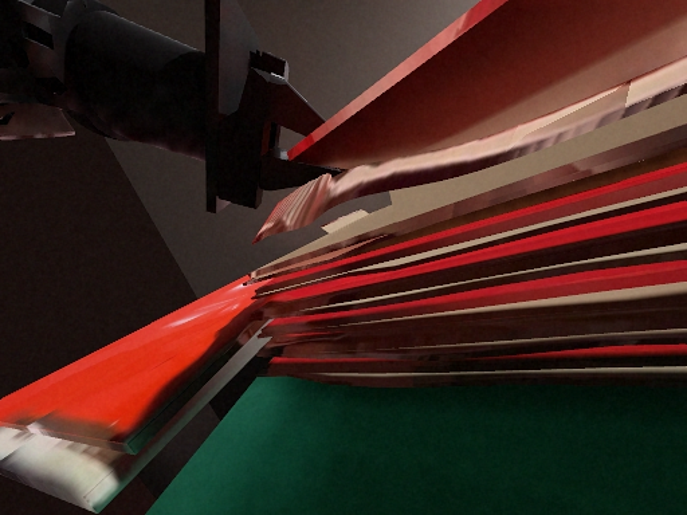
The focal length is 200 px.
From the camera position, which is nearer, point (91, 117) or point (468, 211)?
point (468, 211)

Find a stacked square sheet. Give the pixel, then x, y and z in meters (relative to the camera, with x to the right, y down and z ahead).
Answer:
(619, 153), at (0.072, -0.027, 0.052)

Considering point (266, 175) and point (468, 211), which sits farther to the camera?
point (266, 175)

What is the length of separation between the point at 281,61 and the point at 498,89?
0.127 m

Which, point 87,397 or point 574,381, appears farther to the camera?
point 87,397

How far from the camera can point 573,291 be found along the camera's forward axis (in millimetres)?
61

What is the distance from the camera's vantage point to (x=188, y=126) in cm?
10.6

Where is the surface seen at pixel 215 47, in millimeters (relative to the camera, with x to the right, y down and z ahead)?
(-57, -94, 89)

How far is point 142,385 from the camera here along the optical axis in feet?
0.344

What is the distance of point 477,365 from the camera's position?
0.243ft

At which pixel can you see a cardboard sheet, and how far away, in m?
(584, 344), 0.059 m

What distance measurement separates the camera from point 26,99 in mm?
110

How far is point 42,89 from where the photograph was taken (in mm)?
86

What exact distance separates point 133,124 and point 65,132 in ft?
0.198

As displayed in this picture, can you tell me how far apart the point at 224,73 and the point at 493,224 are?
13.9 cm

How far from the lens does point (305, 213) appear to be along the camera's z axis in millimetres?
98

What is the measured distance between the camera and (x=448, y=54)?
0.053 meters

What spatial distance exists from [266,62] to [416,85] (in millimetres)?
119

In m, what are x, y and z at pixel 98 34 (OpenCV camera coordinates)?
(-0.109, -0.100, 0.089)
